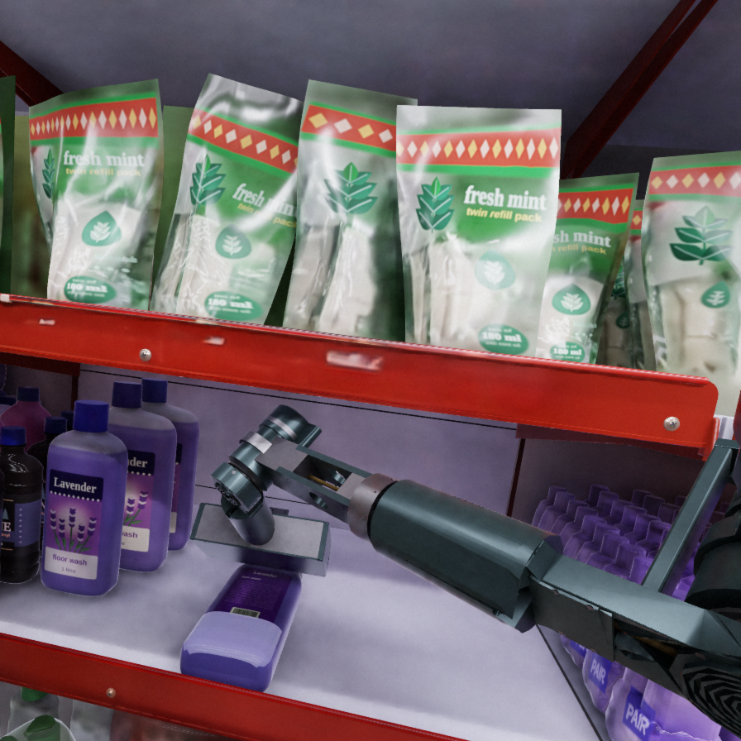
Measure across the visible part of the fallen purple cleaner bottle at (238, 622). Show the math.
Physical size ≈ 9.0 cm
Edges: (206, 611), (286, 639)
Size in pixels = √((286 − 206)² + (639 − 611)²) = 85 px
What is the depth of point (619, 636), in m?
0.214
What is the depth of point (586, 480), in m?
0.843
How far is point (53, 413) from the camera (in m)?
0.984
